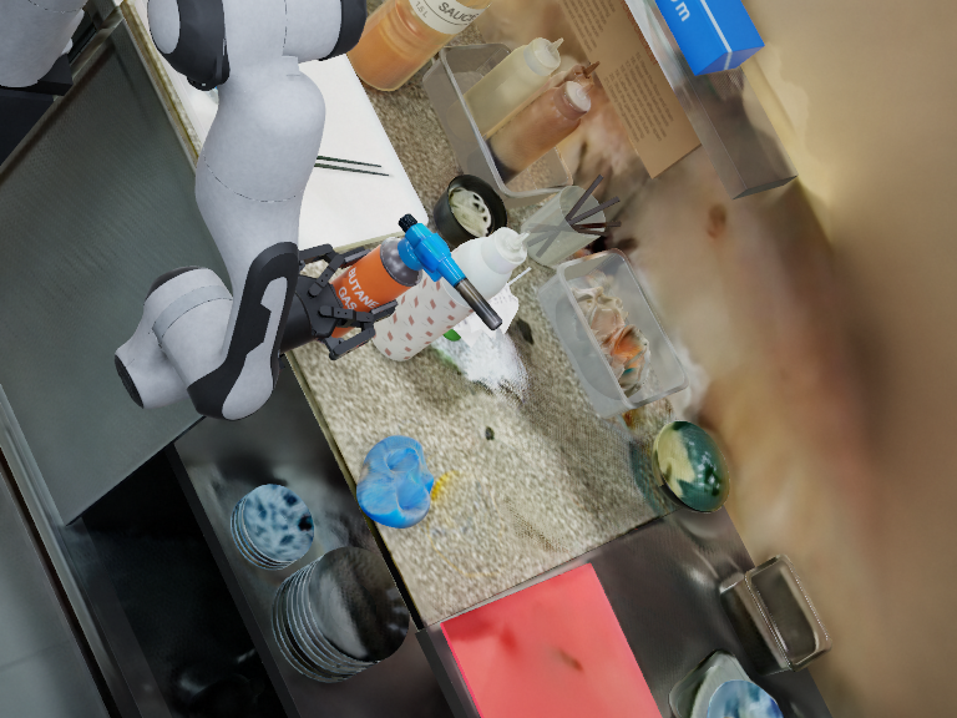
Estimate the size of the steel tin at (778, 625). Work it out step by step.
Physical size: about 15.1 cm
Opposite edges: (750, 571), (801, 669)
Size in pixels = sqrt((801 - 750)^2 + (669 - 571)^2) = 110 px
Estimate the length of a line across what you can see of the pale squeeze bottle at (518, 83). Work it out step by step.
Physical size: about 6.3 cm
Opposite edges: (500, 62), (529, 97)
Size in pixels = sqrt((529 - 500)^2 + (97 - 62)^2) = 45 px
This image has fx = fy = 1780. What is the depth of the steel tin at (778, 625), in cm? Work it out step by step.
Distance from the camera = focal length * physical size / size in pixels = 1780 * 15.1 / 110 = 244.3 cm
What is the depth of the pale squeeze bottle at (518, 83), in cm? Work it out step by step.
Distance from the camera = focal length * physical size / size in pixels = 1780 * 6.3 / 45 = 249.2 cm
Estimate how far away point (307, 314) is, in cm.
208.4
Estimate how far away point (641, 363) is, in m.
2.563
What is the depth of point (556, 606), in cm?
231.9
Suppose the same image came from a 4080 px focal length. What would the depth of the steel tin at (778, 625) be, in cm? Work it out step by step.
Distance from the camera = focal length * physical size / size in pixels = 4080 * 15.1 / 110 = 560.1 cm
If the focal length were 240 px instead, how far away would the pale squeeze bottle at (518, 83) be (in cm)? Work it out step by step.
Distance from the camera = focal length * physical size / size in pixels = 240 * 6.3 / 45 = 33.6 cm
